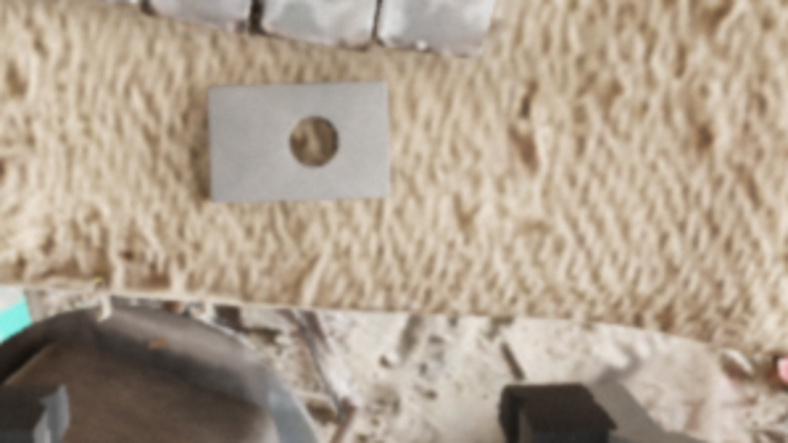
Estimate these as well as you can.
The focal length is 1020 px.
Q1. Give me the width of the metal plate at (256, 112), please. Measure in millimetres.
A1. 25

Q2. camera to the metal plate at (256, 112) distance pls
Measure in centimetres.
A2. 21.3

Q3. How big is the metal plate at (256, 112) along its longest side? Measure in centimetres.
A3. 3.8

